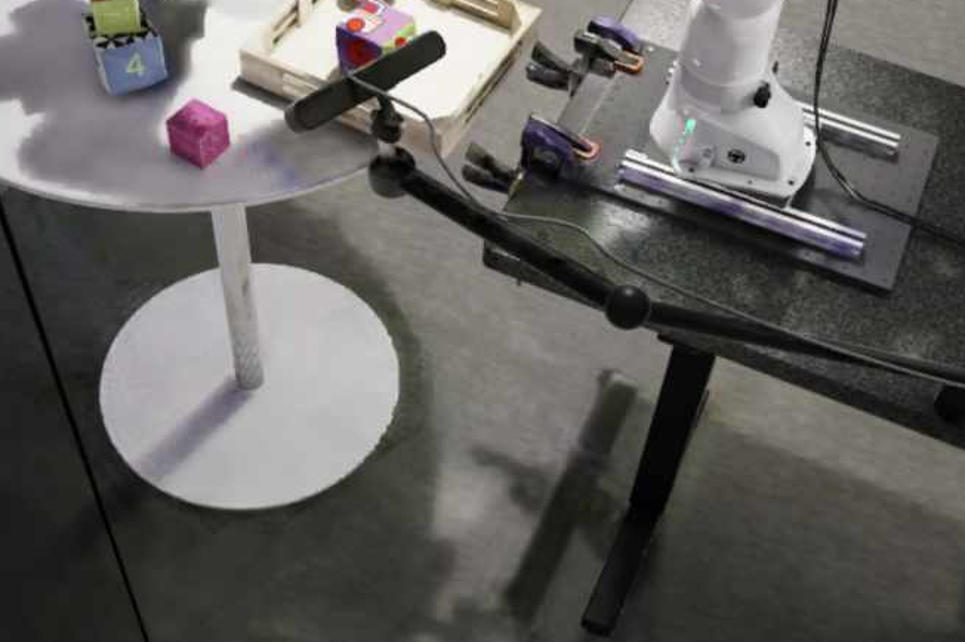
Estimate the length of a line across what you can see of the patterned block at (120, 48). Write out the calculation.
Actual size: about 8.9 cm
Opposite edges: (93, 56), (162, 37)
Size in the image = sqrt((162 - 93)^2 + (56 - 37)^2) = 72 px
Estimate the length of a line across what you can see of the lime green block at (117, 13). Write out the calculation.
Actual size: about 5.6 cm
Opposite edges: (93, 17), (138, 10)
Size in the image = sqrt((138 - 93)^2 + (17 - 10)^2) = 46 px
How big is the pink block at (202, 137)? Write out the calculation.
Actual size: about 7.4 cm
Opposite edges: (178, 111), (219, 156)
Size in the image = sqrt((219 - 178)^2 + (156 - 111)^2) = 61 px
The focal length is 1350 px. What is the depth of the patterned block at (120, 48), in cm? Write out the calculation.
Depth = focal length * actual size / size in the image = 1350 * 8.9 / 72 = 166.9 cm
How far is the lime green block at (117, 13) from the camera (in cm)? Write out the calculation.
Depth = focal length * actual size / size in the image = 1350 * 5.6 / 46 = 164.3 cm
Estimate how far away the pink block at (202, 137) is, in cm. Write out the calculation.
Depth = focal length * actual size / size in the image = 1350 * 7.4 / 61 = 163.8 cm
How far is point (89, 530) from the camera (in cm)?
254.3
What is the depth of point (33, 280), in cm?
288.7
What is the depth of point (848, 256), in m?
1.753
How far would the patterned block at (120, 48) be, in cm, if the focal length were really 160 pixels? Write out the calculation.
Depth = focal length * actual size / size in the image = 160 * 8.9 / 72 = 19.8 cm
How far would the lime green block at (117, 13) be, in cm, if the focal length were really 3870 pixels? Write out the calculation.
Depth = focal length * actual size / size in the image = 3870 * 5.6 / 46 = 471.1 cm
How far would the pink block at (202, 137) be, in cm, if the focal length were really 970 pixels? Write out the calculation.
Depth = focal length * actual size / size in the image = 970 * 7.4 / 61 = 117.7 cm
